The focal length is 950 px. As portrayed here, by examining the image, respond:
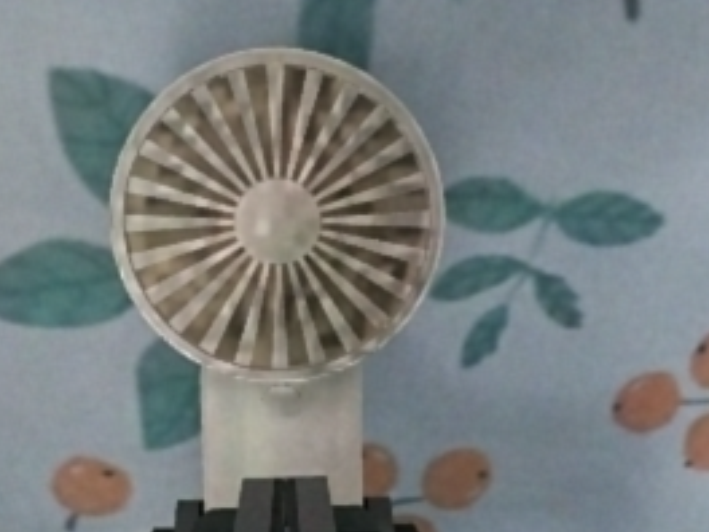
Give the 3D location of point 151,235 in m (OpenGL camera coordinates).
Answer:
(-0.038, 0.006, -0.179)

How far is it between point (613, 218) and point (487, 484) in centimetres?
8.8

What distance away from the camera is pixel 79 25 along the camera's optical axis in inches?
8.13

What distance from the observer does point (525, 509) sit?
282 mm

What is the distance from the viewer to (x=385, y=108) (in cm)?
17.7

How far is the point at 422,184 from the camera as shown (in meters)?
0.18

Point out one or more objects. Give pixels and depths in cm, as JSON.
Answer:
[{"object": "beige mini fan", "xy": [275, 251], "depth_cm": 17.9}]

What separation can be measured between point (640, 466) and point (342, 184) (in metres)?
0.15

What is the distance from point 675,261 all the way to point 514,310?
0.137ft

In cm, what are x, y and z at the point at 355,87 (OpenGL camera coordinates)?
(0.0, 3.3, -17.7)

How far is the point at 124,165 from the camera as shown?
0.17 metres

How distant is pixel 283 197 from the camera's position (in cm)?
17.8

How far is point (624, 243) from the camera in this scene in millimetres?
241

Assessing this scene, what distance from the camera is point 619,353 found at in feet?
0.84
